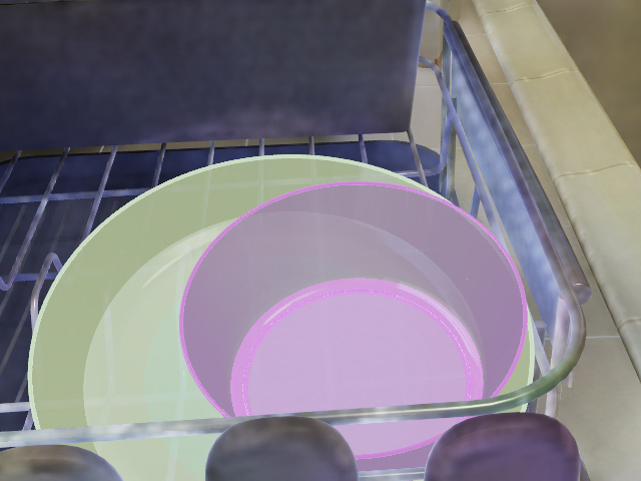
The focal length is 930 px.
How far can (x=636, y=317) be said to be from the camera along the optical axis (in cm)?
49.2

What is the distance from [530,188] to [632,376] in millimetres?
149

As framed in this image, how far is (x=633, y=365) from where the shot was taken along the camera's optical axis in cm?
47.0

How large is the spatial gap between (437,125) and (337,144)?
12.1 centimetres

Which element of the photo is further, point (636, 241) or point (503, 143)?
point (636, 241)

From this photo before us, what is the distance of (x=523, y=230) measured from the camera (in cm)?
39.8

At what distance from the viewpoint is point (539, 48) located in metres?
0.792

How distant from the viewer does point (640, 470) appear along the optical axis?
0.414 m

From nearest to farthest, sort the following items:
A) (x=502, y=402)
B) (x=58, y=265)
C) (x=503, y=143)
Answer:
(x=502, y=402), (x=503, y=143), (x=58, y=265)

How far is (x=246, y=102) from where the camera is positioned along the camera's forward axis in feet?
1.779

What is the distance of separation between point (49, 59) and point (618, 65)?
40.40 inches

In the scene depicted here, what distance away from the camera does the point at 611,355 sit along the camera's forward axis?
0.478m

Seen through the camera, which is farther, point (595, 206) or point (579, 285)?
point (595, 206)

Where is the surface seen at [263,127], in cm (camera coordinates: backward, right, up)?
(-55.5, -3.4, 6.7)

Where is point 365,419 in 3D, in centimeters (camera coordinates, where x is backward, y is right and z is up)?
(-26.9, 1.3, -5.2)

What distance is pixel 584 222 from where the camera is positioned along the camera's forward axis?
571mm

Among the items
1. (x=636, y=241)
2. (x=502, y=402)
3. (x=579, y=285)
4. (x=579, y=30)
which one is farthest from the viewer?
(x=579, y=30)

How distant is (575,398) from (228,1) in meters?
0.273

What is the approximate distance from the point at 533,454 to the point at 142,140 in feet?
1.235

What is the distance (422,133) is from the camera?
2.275 feet

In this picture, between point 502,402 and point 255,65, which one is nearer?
point 502,402

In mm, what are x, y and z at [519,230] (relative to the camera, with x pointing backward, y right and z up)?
(-406, 87, 4)

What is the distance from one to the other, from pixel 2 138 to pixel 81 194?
0.229ft
